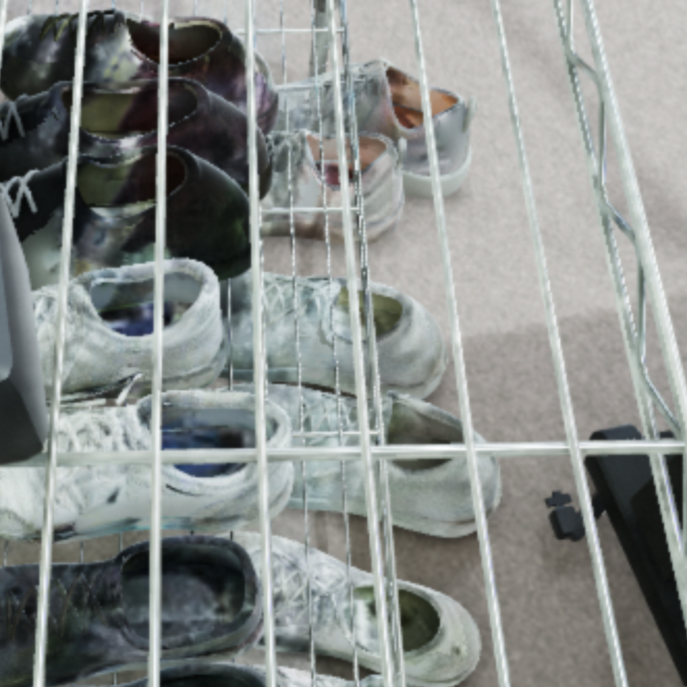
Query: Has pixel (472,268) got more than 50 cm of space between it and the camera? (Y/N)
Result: Y
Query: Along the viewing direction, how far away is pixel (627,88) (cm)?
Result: Looks like 124.1 cm.
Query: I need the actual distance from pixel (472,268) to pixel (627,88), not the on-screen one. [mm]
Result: Straight line: 356 mm.
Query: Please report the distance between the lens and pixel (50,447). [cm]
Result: Depth: 24.2 cm.
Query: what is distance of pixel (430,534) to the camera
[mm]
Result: About 861 mm from the camera.
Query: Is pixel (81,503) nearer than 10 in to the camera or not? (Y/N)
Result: N
